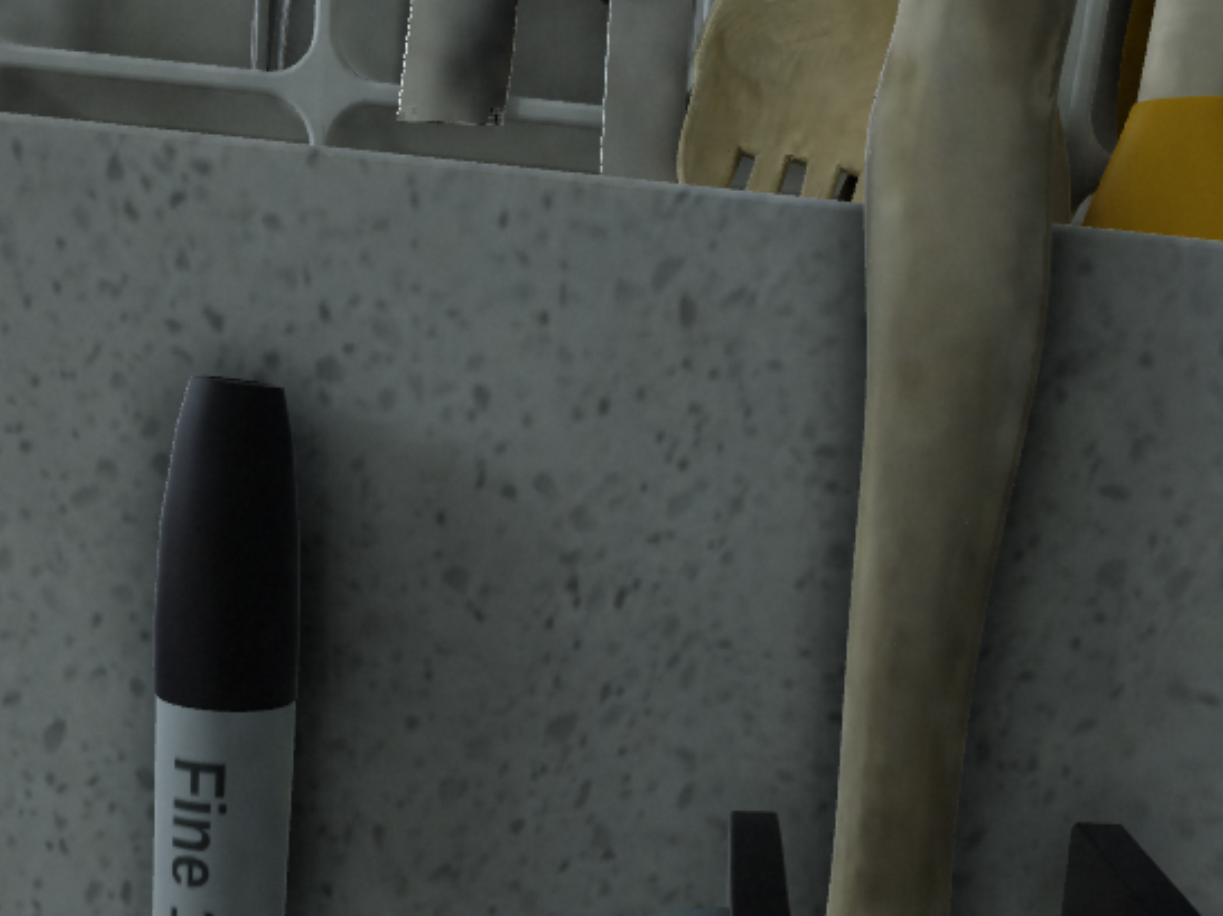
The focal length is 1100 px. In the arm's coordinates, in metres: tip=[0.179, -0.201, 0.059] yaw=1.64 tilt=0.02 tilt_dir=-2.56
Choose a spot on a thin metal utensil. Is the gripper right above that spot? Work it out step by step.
Thin metal utensil: at (267, 16)
Where the gripper would land: (903, 844)
Gap right in the picture ~ -0.164 m
Gap up in the picture ~ 0.168 m
Picture right, in the arm's axes = (cos(yaw), sin(yaw)) = (cos(1.64), sin(1.64)) = (-0.069, 0.998)
Picture up, in the arm's axes = (-sin(yaw), cos(yaw)) = (-0.998, -0.069)
Move = gap right * picture right + gap up * picture up = -0.164 * (-0.069, 0.998) + 0.168 * (-0.998, -0.069) = (-0.156, -0.175) m
New position = tip + move = (0.179, -0.201) + (-0.156, -0.175) = (0.023, -0.376) m
Length of the move = sqrt((-0.156)**2 + (-0.175)**2) = 0.234 m
Lined up (within 0.02 m)? 0.234 >= 0.02, so no
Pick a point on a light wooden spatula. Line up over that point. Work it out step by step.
Light wooden spatula: at (950, 178)
Where the gripper would land: (903, 844)
Gap right in the picture ~ 0.000 m
Gap up in the picture ~ 0.103 m
Picture right, in the arm's axes = (cos(yaw), sin(yaw)) = (cos(1.64), sin(1.64)) = (-0.069, 0.998)
Picture up, in the arm's axes = (-sin(yaw), cos(yaw)) = (-0.998, -0.069)
Move = gap right * picture right + gap up * picture up = 0.000 * (-0.069, 0.998) + 0.103 * (-0.998, -0.069) = (-0.103, -0.007) m
New position = tip + move = (0.179, -0.201) + (-0.103, -0.007) = (0.076, -0.208) m
Length of the move = sqrt((-0.103)**2 + (-0.007)**2) = 0.103 m
Already lined up (within 0.02 m)? 0.103 >= 0.02, so no
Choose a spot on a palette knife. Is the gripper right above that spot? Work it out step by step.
Palette knife: at (464, 36)
Where the gripper would land: (903, 844)
Gap right in the picture ~ -0.101 m
Gap up in the picture ~ 0.154 m
Picture right, in the arm's axes = (cos(yaw), sin(yaw)) = (cos(1.64), sin(1.64)) = (-0.069, 0.998)
Picture up, in the arm's axes = (-sin(yaw), cos(yaw)) = (-0.998, -0.069)
Move = gap right * picture right + gap up * picture up = -0.101 * (-0.069, 0.998) + 0.154 * (-0.998, -0.069) = (-0.147, -0.111) m
New position = tip + move = (0.179, -0.201) + (-0.147, -0.111) = (0.032, -0.312) m
Length of the move = sqrt((-0.147)**2 + (-0.111)**2) = 0.184 m
Lined up (within 0.02 m)? 0.184 >= 0.02, so no
